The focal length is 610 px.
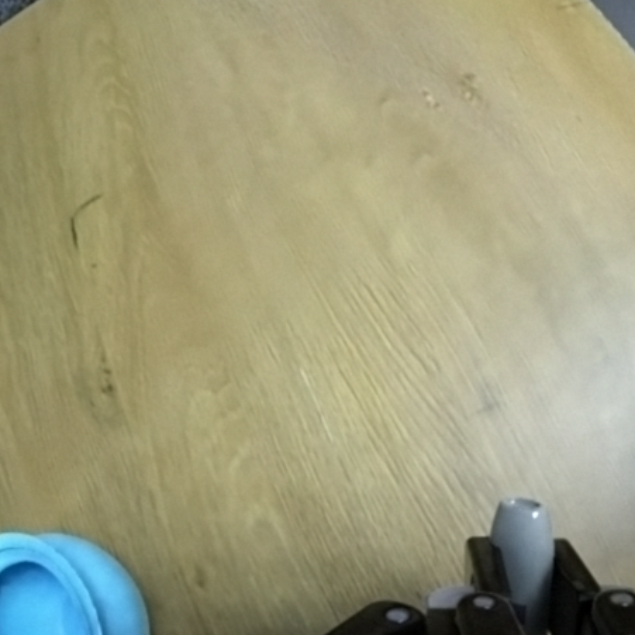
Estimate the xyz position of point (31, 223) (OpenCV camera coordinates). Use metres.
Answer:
(-0.204, -0.075, 0.409)

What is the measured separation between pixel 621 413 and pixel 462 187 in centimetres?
15.4

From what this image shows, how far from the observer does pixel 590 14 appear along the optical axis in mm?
371

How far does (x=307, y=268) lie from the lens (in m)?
0.34

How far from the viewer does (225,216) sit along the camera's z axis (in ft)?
1.21

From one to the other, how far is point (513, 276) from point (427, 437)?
0.10 metres

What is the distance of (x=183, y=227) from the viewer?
374 mm

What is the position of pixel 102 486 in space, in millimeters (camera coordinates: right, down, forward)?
(-127, 91, 333)

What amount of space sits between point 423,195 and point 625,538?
218 millimetres

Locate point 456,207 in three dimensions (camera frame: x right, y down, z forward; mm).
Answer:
(76, -64, 339)

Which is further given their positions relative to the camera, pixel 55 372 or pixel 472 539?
pixel 55 372

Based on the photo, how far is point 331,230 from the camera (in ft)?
1.15

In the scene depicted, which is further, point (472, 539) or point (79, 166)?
point (79, 166)

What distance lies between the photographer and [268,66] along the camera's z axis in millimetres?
404

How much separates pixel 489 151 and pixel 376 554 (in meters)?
0.24

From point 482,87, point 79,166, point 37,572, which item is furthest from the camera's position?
point 79,166

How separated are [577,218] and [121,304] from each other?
270 millimetres

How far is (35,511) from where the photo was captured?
0.34 meters

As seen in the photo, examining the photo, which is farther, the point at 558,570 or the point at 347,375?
the point at 347,375

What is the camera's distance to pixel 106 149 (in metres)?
0.41

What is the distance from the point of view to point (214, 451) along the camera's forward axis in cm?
32.3

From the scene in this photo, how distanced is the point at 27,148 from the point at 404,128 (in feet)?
0.94

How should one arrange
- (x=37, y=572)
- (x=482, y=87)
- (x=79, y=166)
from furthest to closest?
(x=79, y=166), (x=482, y=87), (x=37, y=572)
